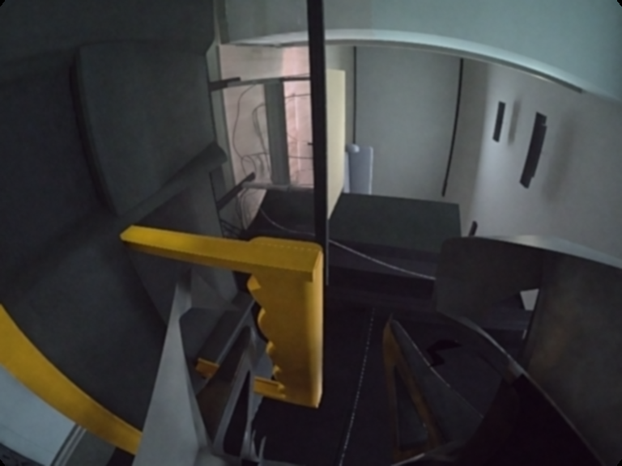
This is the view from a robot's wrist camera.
Question: How much approach distance remains between the fingertips and the spot at (173, 102) (m)?
Answer: Around 0.052 m.

Question: Give the straight-line distance between the spot at (69, 99) and the tool tip. In m, please.
Answer: Around 0.138 m.

Question: Along the gripper's forward direction, how far do the fingertips have left to the spot at (160, 13) (m)?
Answer: Around 0.048 m.

